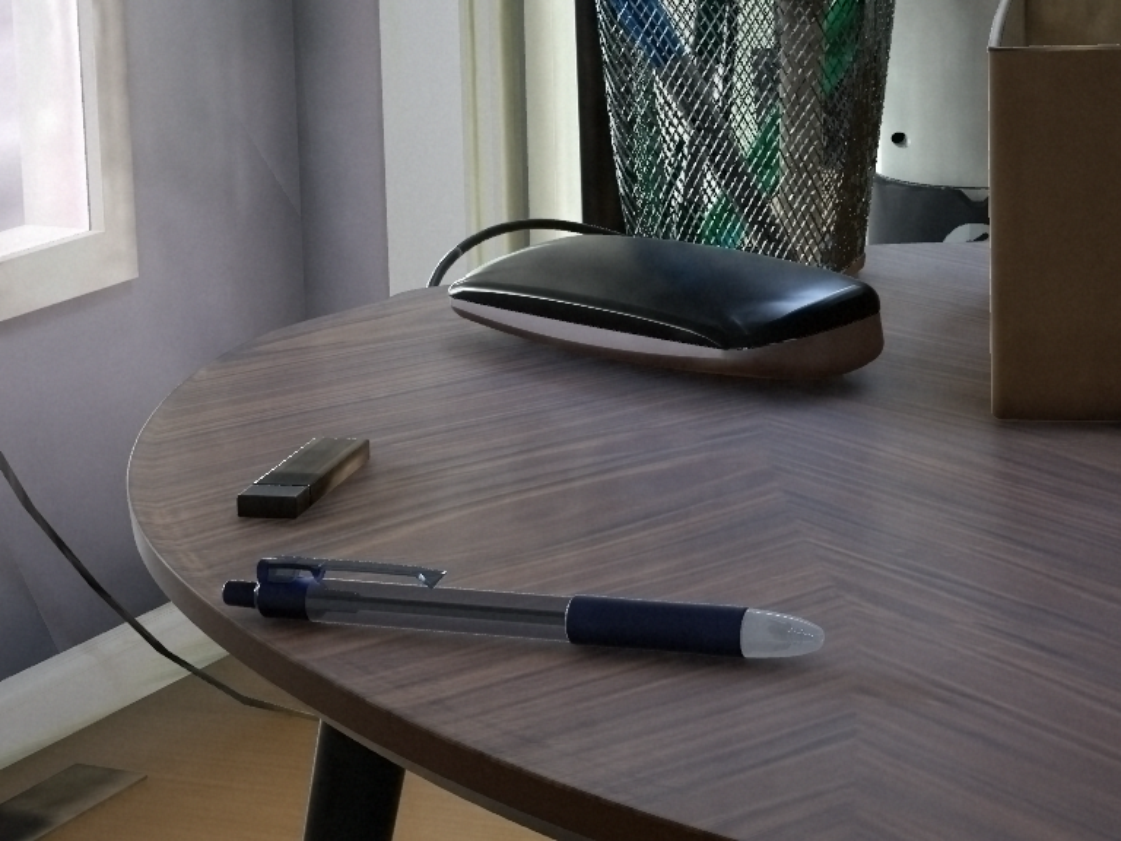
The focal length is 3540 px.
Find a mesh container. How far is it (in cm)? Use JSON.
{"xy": [867, 118], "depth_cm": 122.0}
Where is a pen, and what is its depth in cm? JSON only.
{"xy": [546, 621], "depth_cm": 77.7}
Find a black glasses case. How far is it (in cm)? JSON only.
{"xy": [600, 278], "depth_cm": 109.4}
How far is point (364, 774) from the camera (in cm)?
110.7
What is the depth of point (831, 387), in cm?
106.1
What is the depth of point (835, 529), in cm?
88.4
